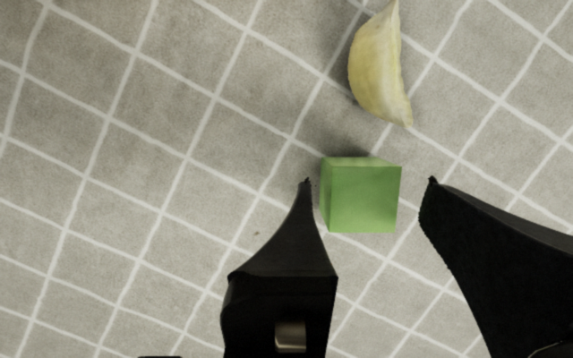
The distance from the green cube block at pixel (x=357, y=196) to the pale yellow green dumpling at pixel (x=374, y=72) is 6 centimeters.
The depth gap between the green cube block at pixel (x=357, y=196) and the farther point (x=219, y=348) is 6 centimeters.
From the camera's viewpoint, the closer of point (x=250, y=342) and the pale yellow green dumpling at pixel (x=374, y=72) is point (x=250, y=342).
